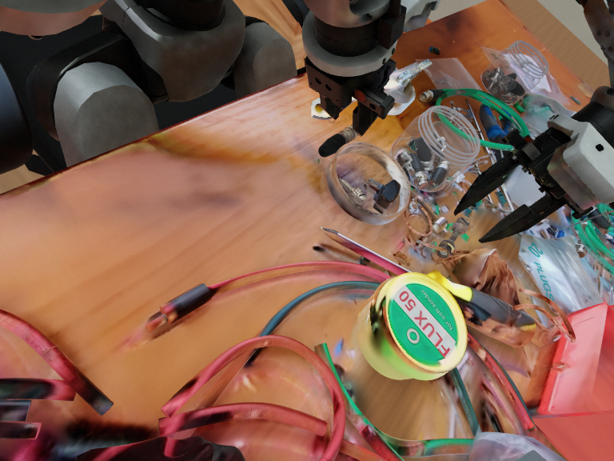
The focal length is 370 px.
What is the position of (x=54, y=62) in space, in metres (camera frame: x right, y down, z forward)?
(-0.245, -0.163, 0.362)

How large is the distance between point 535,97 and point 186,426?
0.65 m

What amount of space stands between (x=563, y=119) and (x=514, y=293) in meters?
0.16

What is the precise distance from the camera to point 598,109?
0.30m

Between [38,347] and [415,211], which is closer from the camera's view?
[38,347]

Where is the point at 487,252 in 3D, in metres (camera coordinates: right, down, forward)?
(0.176, 0.021, 0.364)

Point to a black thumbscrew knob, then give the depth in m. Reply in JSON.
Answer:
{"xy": [388, 194], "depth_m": 0.349}

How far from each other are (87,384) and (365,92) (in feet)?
0.82

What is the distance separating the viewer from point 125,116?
0.37 metres

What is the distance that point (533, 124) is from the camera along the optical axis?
0.55 metres

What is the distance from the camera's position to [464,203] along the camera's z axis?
35.7 centimetres

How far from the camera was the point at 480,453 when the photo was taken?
0.821ft

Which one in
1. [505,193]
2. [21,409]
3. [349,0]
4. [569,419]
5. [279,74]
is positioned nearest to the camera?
[21,409]

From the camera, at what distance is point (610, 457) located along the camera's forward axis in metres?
0.27

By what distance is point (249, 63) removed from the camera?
0.48 metres

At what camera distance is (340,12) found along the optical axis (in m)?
0.21

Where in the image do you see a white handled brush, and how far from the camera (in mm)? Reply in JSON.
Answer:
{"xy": [400, 81], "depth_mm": 409}

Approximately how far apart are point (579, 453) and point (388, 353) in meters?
0.18

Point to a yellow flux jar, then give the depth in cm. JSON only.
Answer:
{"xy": [366, 313], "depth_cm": 27.2}

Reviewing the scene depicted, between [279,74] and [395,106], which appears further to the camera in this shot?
[279,74]
